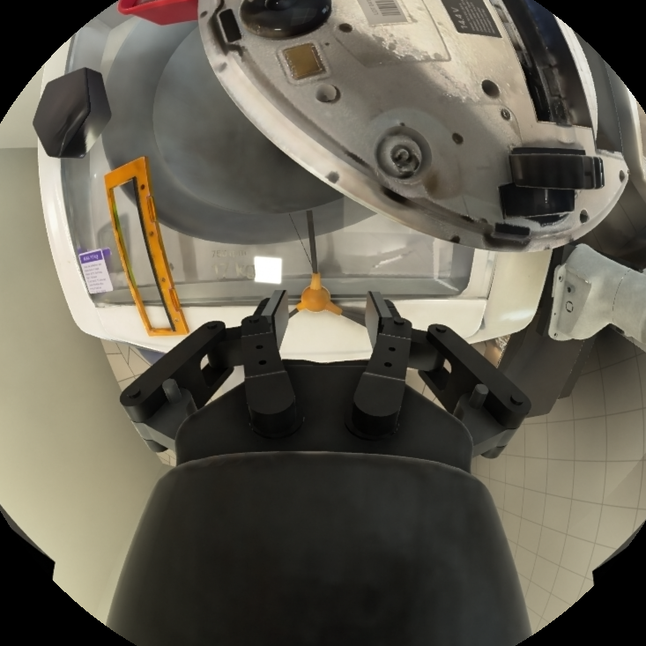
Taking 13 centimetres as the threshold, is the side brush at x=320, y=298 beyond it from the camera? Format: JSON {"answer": true}
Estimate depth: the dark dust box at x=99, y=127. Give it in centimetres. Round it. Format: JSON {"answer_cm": 14}
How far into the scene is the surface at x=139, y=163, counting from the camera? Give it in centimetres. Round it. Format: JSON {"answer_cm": 17}
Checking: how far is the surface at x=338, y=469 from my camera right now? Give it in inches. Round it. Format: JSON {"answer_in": 1}
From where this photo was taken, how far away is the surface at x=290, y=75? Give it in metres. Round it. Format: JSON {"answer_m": 0.08}
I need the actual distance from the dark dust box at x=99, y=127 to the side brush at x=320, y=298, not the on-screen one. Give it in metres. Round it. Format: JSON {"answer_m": 0.30}
